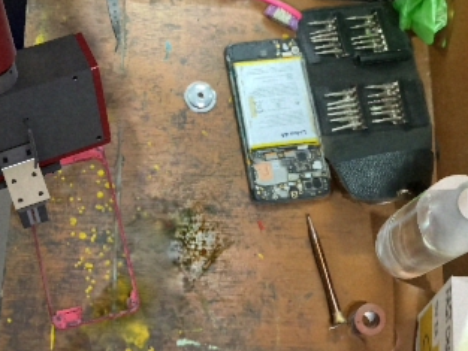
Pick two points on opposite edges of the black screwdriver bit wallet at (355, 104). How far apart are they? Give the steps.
Physical span ≈ 10.7 cm
Edge pixels: (315, 114), (421, 89)
Span in the image = √((421 - 315)² + (114 - 89)²) = 109 px
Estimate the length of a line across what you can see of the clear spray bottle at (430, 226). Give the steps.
Physical span ≈ 5.5 cm
Edge pixels: (416, 197), (448, 261)
Span in the image = √((448 - 416)² + (261 - 197)²) = 72 px
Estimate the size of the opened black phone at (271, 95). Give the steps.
Physical span ≈ 15.8 cm
Edge pixels: (261, 38), (291, 201)
Span in the image = √((291 - 261)² + (201 - 38)²) = 166 px
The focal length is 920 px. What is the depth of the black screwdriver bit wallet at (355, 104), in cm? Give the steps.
Distance from the camera = focal length · physical span / span in the image = 920 · 10.7 / 109 = 90.3 cm
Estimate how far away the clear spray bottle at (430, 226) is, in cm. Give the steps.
Distance from the camera = focal length · physical span / span in the image = 920 · 5.5 / 72 = 70.3 cm
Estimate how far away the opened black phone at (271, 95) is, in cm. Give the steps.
Distance from the camera = focal length · physical span / span in the image = 920 · 15.8 / 166 = 87.6 cm
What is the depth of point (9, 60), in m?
0.639
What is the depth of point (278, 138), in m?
0.833
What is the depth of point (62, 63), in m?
0.671
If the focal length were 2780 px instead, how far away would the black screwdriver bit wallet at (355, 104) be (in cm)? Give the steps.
Distance from the camera = focal length · physical span / span in the image = 2780 · 10.7 / 109 = 272.9 cm
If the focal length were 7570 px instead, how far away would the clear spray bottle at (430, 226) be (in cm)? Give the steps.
Distance from the camera = focal length · physical span / span in the image = 7570 · 5.5 / 72 = 578.3 cm
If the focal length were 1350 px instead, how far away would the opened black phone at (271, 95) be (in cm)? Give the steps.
Distance from the camera = focal length · physical span / span in the image = 1350 · 15.8 / 166 = 128.5 cm
